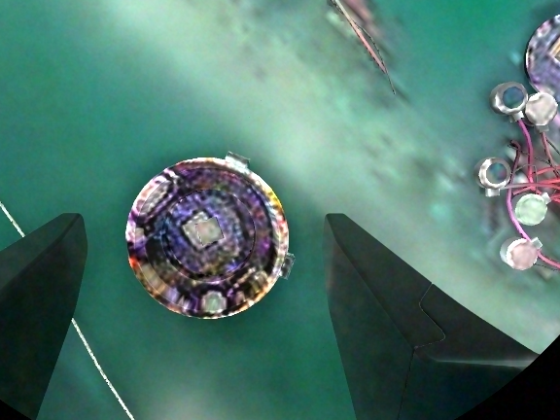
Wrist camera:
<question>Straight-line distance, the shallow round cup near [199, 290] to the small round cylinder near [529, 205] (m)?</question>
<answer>Looks like 0.084 meters.</answer>
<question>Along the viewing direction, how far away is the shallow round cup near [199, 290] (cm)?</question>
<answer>About 13.5 centimeters.</answer>
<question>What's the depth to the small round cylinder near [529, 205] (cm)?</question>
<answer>It's 13.9 centimeters away.</answer>
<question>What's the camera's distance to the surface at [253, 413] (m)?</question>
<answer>Roughly 0.144 meters.</answer>
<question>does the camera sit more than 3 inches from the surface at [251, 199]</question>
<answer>Yes</answer>
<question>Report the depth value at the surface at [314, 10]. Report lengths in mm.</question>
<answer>135 millimeters, roughly.</answer>
